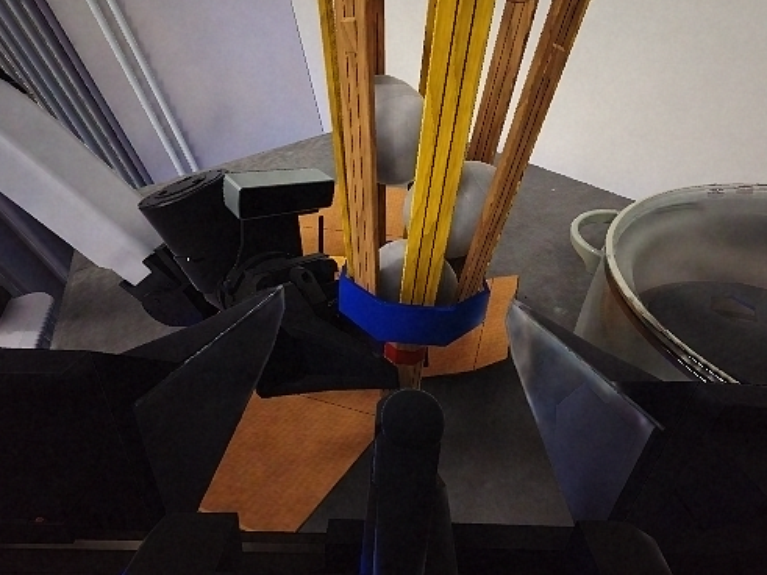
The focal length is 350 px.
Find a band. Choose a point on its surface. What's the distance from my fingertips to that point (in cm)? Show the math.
Where the fingertips would meet: at (395, 306), depth: about 13.6 cm
Band: at (363, 311), depth: about 13.3 cm
Ahead = object depth - fingertip depth = 13.3 - 13.6 = -0.3 cm
Right of the fingertips: about -1.2 cm
Down from the fingertips: about 0.2 cm
Straight-line distance = sqrt(ahead^2 + right^2 + down^2) = sqrt((-0.3)^2 + (-1.2)^2 + 0.2^2) = 1.3 cm
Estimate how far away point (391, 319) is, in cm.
12.6
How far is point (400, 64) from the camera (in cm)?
91.1
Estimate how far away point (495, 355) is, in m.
0.299
